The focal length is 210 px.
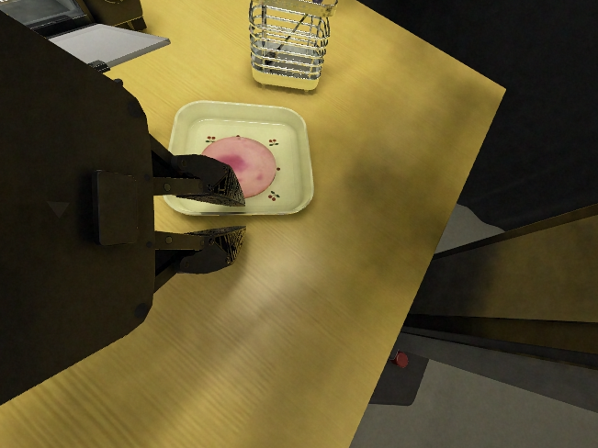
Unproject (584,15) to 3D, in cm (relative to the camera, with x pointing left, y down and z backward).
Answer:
(-76.9, -56.0, -53.3)

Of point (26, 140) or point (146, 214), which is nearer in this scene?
point (26, 140)

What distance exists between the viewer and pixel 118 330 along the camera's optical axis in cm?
6.4

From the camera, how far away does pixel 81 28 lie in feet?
0.826

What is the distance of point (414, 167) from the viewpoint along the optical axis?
0.292 meters

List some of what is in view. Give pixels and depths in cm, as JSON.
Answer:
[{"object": "silver wire utensil basket", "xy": [301, 60], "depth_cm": 32.7}, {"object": "white square food dish", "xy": [287, 196], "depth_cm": 24.1}]

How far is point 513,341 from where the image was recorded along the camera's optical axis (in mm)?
168

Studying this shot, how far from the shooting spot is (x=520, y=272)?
197 millimetres

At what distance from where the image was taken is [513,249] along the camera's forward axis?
0.727 feet

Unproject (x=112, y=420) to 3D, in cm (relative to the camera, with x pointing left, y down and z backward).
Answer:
(13.6, 14.4, -15.4)

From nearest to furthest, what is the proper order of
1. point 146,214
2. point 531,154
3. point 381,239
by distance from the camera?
point 146,214
point 381,239
point 531,154

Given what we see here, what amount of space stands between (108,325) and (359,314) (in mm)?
196

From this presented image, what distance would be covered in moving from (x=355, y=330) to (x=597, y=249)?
0.657ft

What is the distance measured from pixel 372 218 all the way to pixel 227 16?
1.416 ft

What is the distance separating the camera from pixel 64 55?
5.2 cm

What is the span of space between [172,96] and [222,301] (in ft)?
0.893

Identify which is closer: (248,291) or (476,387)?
(248,291)

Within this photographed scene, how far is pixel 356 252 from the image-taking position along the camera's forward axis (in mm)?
231
